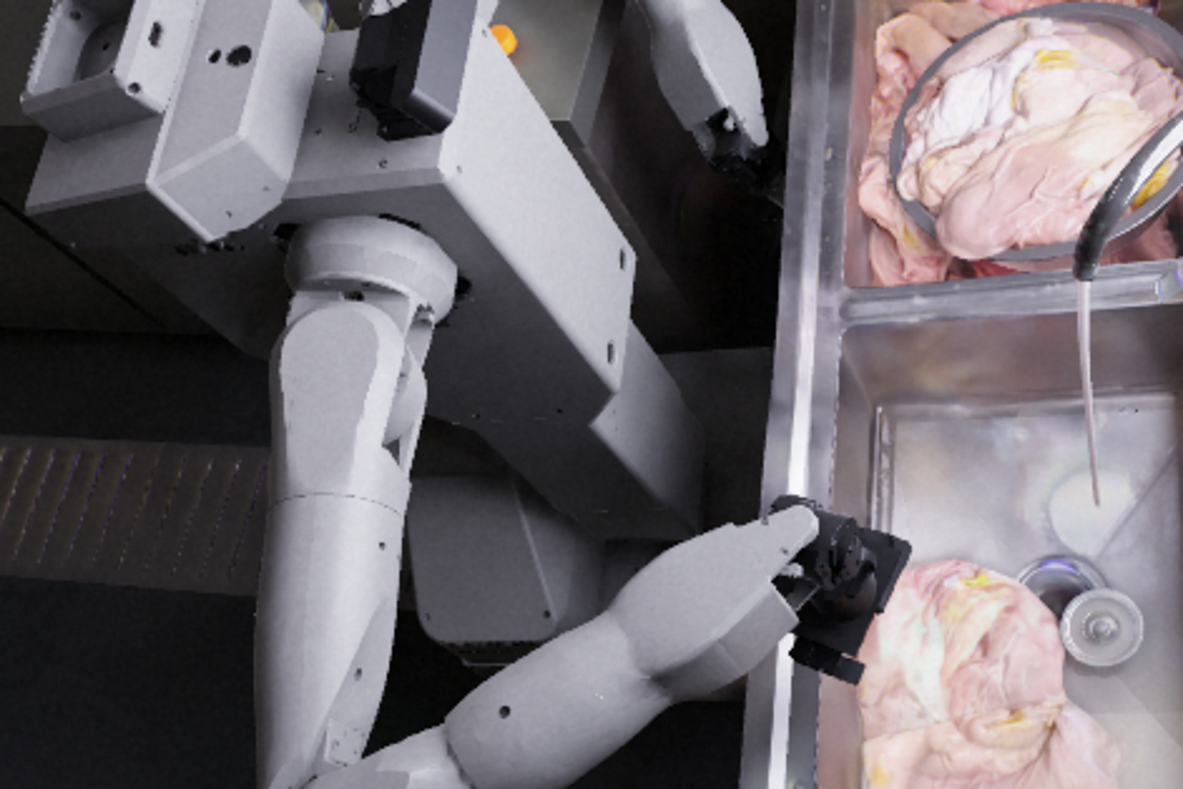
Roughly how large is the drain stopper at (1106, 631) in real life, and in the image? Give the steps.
Actual span ≈ 8.5 cm
Endpoints: (1072, 598), (1130, 655)
Span in the image = √((1130 - 1072)² + (655 - 598)²) = 81 px
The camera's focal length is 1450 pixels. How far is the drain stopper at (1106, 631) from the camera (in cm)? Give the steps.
Depth = focal length · actual span / span in the image = 1450 · 8.5 / 81 = 152.2 cm
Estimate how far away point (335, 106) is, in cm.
131.1
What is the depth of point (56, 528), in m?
2.718
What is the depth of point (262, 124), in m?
1.251
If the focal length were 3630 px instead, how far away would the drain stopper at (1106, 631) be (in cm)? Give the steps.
Depth = focal length · actual span / span in the image = 3630 · 8.5 / 81 = 380.9 cm
